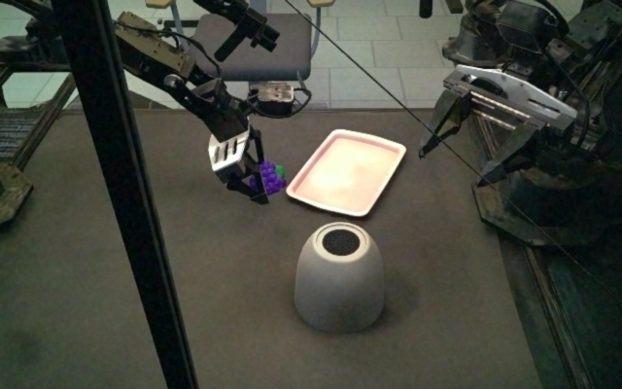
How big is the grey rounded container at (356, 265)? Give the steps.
Real size ≈ 14.6 cm
Edges: (339, 221), (339, 333)
Size in pixels = 333 − 221 = 112 px
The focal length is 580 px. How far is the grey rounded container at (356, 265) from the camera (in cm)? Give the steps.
Distance = focal length × real size / size in pixels = 580 × 14.6 / 112 = 75.6 cm
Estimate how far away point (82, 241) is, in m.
0.898
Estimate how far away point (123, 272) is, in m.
0.847
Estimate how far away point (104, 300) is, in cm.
80.8
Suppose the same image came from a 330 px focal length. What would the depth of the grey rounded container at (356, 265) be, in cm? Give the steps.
Distance = focal length × real size / size in pixels = 330 × 14.6 / 112 = 43.0 cm
